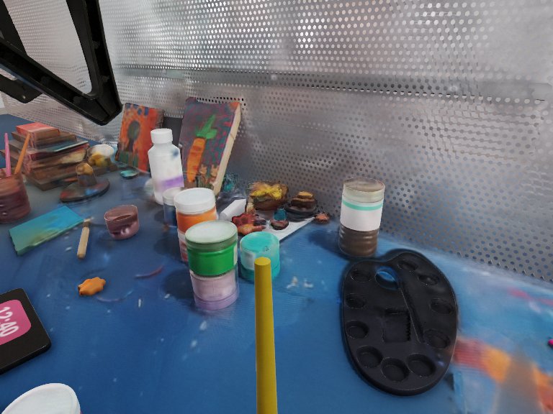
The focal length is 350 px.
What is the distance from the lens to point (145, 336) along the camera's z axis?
425 millimetres

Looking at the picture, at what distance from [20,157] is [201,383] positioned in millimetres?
619

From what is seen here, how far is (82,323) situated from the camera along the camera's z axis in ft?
1.467

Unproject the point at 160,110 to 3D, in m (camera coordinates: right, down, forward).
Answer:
(-0.310, -0.258, 0.938)

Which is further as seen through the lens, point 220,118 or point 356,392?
point 220,118

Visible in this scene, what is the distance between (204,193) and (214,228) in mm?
115

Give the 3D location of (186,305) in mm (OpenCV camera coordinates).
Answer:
(-121, 133, 474)

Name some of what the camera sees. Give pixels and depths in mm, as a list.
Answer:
- brown white jar (367, 218): 534 mm
- yellow handled paintbrush (263, 344): 72 mm
- black palette (392, 334): 416 mm
- teal painted board (57, 226): 664 mm

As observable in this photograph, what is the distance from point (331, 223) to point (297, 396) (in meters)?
0.370

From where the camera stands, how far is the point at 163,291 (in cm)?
50.2

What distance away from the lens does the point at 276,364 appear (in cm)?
38.6

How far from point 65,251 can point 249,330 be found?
382 millimetres

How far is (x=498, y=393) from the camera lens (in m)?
0.349

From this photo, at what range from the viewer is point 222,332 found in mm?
429

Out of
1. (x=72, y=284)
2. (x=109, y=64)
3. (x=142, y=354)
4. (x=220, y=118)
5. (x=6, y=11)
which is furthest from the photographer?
(x=220, y=118)

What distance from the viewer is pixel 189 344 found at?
16.25 inches

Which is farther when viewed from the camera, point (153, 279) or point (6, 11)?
point (153, 279)

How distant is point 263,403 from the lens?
78 millimetres
